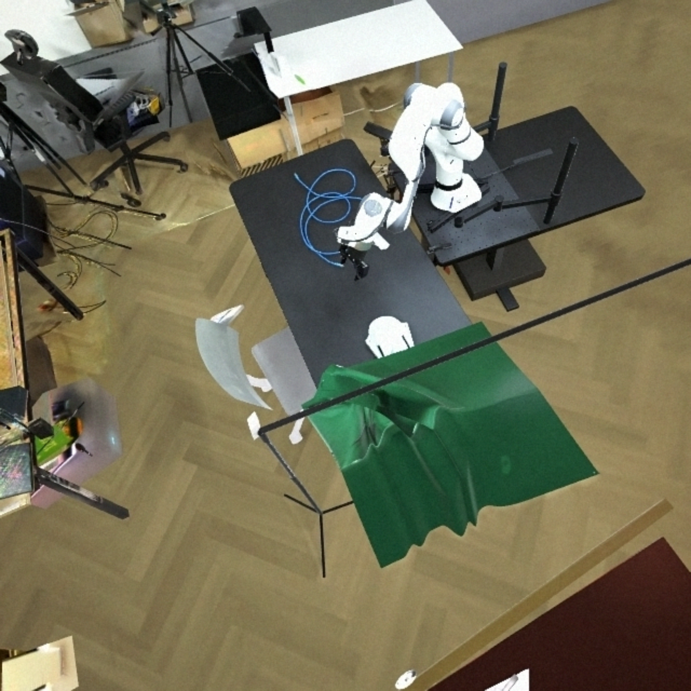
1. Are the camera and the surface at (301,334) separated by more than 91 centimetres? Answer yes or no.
Yes
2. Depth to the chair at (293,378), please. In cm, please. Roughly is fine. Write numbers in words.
Two hundred fifty centimetres
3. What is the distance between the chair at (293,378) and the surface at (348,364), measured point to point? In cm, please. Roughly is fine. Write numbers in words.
Forty-three centimetres
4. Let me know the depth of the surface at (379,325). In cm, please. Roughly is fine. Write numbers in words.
Two hundred twenty-one centimetres
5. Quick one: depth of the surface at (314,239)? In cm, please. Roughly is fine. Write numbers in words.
Two hundred forty-eight centimetres
